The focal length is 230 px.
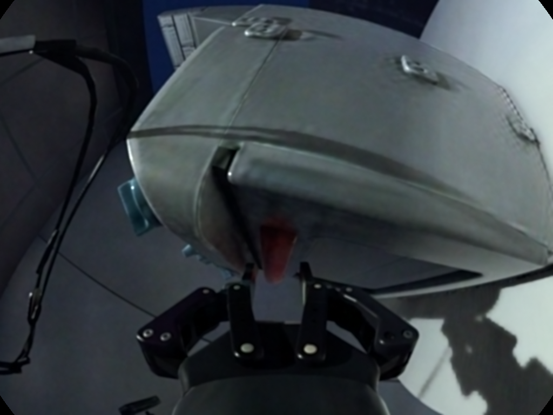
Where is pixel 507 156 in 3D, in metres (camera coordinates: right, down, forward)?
(0.188, -0.041, 0.116)

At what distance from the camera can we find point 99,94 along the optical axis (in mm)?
1078

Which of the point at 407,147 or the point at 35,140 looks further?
the point at 35,140

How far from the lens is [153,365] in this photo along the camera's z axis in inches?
3.28

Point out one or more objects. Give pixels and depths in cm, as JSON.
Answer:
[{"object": "grey stove", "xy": [447, 168], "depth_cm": 10.9}]

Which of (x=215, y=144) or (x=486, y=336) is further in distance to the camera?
(x=486, y=336)

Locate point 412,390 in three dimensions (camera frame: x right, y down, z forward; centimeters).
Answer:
(21.3, 28.6, 23.5)

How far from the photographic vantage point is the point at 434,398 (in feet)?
0.60

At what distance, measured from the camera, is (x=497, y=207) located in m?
0.10

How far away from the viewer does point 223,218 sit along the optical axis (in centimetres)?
14.9

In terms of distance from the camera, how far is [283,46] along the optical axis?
0.15m

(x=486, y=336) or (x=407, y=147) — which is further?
(x=486, y=336)

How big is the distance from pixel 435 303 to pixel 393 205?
31.1 cm

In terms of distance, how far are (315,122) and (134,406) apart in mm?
664

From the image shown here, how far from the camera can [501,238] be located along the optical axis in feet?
0.30

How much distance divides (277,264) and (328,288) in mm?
54

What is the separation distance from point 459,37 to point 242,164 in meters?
0.56

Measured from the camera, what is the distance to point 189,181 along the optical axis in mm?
106
